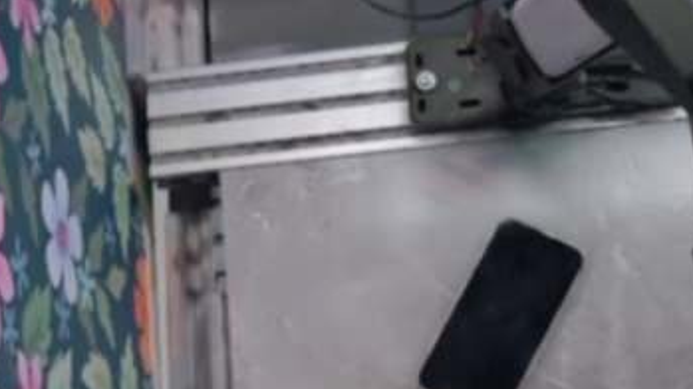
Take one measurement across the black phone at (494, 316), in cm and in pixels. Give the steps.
Real size ≈ 7.2 cm
Opposite edges: (457, 297), (543, 343)
Size in the image = sqrt((543 - 457)^2 + (343 - 297)^2) = 98 px
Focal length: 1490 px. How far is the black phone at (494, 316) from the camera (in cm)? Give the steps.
Depth = focal length * real size / size in the image = 1490 * 7.2 / 98 = 109.5 cm
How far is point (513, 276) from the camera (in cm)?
109.2
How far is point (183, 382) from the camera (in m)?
1.168
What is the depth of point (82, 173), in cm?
103.4
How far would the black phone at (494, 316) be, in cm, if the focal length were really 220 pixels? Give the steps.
Depth = focal length * real size / size in the image = 220 * 7.2 / 98 = 16.2 cm
